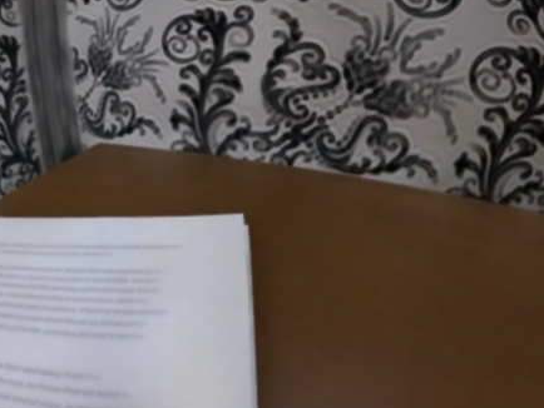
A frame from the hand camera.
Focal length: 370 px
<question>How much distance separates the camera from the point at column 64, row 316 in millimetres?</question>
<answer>124mm</answer>
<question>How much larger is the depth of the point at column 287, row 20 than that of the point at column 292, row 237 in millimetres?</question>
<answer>42mm</answer>
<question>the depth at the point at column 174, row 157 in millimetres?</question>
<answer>298mm</answer>
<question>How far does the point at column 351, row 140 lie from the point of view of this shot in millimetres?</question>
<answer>272mm</answer>
